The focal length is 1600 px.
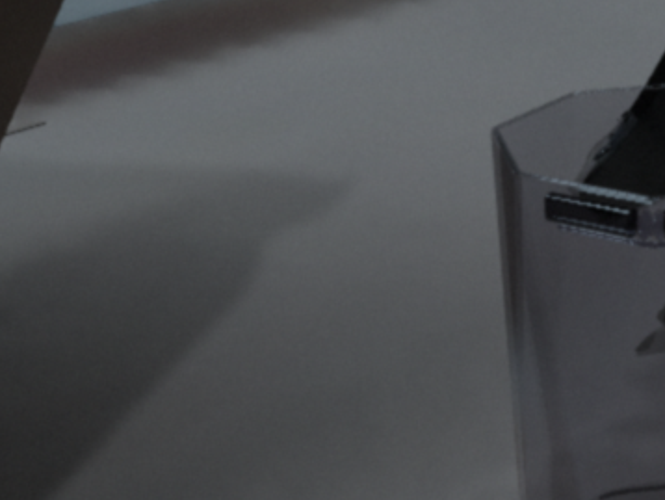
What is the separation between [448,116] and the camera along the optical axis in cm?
72.3

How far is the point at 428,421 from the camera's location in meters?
0.448

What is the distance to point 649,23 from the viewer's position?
33.84 inches

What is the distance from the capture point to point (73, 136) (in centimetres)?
73.2

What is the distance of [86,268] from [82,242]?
27 millimetres

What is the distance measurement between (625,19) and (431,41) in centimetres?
11.0

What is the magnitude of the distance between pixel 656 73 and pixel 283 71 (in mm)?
452

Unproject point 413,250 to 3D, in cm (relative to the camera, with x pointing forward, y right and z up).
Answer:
(57.2, 2.9, 0.0)

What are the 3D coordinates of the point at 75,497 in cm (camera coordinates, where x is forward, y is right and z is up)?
(42.4, -6.7, -6.5)

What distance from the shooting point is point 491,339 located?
1.627ft

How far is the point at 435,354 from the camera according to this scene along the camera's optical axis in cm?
48.9

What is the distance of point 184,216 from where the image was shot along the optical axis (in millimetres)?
622

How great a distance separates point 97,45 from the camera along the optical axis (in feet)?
2.919

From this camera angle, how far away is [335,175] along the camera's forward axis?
2.151 ft

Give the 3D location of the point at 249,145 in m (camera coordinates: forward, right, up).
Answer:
(0.701, -0.035, 0.045)
